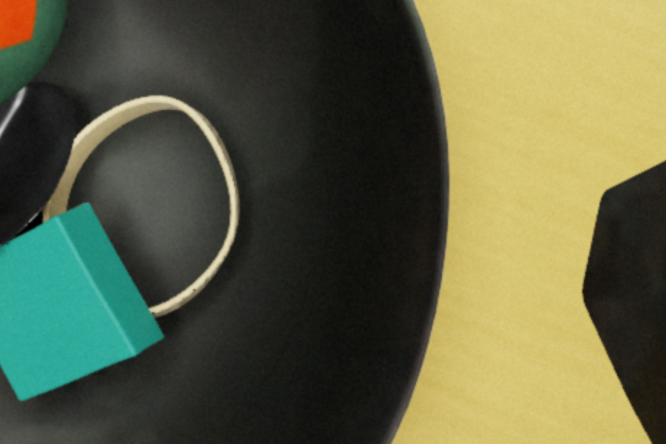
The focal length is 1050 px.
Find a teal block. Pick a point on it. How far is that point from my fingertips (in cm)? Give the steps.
Where the fingertips would meet: at (274, 239), depth ≈ 9.3 cm
Teal block: at (58, 275), depth ≈ 21.0 cm
Ahead = object depth − fingertip depth = 21.0 − 9.3 = 11.7 cm
Right of the fingertips ≈ -3.9 cm
Down from the fingertips ≈ 1.7 cm
Total distance = √(ahead² + right² + down²) = √(11.7² + (-3.9)² + 1.7²) = 12.4 cm
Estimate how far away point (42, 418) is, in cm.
22.8
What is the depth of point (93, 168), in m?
0.239
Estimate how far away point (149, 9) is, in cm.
23.6
